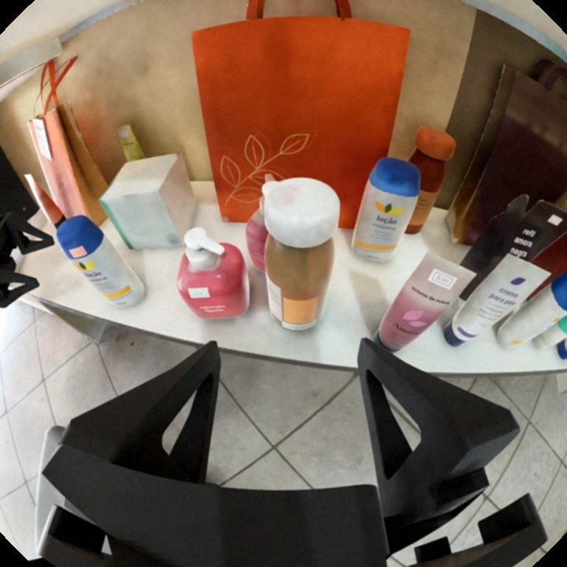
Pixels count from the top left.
Prompt: Where along the depth axis is the white bottle at pixel x=106, y=275, counting from the camera in metres?
Response: 0.240m

Prompt: Range to the paper gift bag at pixel x=71, y=176 in metres?
Response: 0.303m

Prompt: Is the pink cosmetic tube at pixel x=435, y=289 further away from the camera than the pink pump bottle at pixel x=207, y=287?
Response: no

Prompt: From the camera's point of view, is the white tube at pixel x=476, y=311 or the peach cosmetic tube at pixel x=46, y=206 farther away?
Response: the peach cosmetic tube

Prompt: Checking: how far is the pink pump bottle at pixel x=207, y=287 from the paper gift bag at pixel x=71, y=176 in metres?
Response: 0.342m

